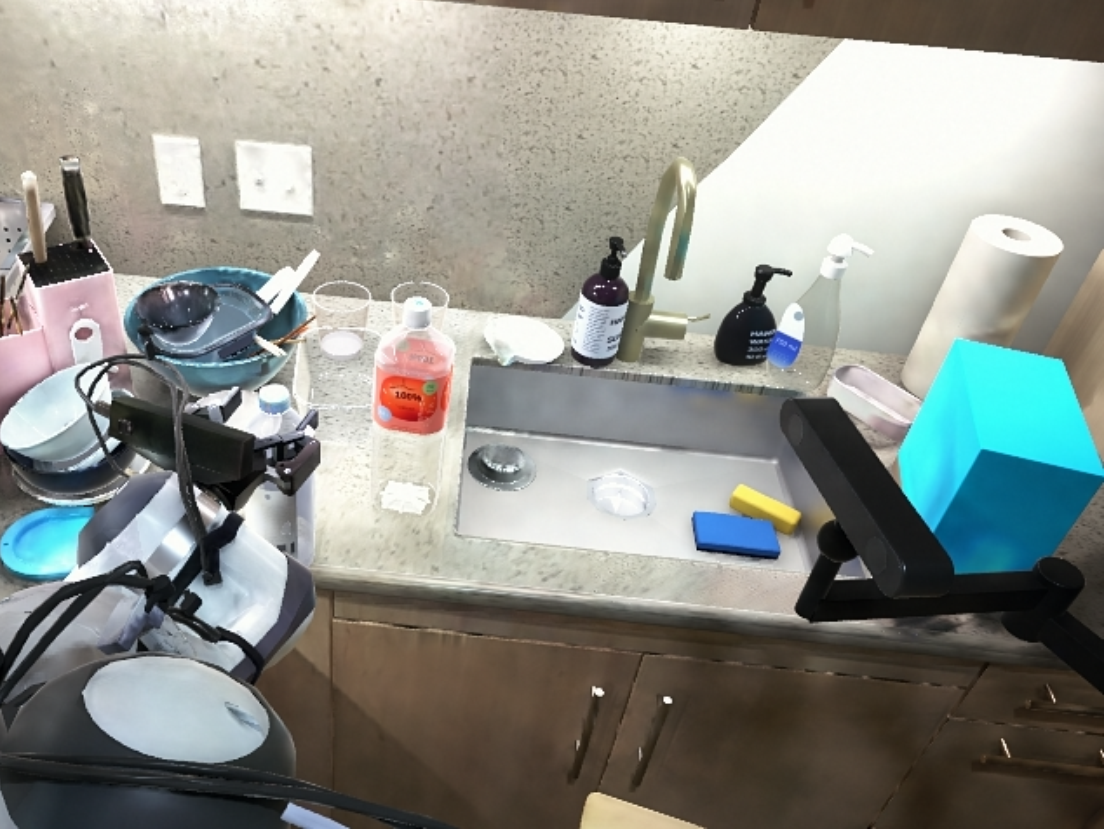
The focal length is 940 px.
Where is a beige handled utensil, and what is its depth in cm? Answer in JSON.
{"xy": [39, 237], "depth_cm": 118.7}
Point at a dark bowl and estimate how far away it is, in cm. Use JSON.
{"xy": [190, 303], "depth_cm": 137.2}
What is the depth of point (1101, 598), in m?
1.206
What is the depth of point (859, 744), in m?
1.312
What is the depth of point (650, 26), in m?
1.326
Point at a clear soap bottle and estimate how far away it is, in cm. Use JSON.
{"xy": [817, 335], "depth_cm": 143.7}
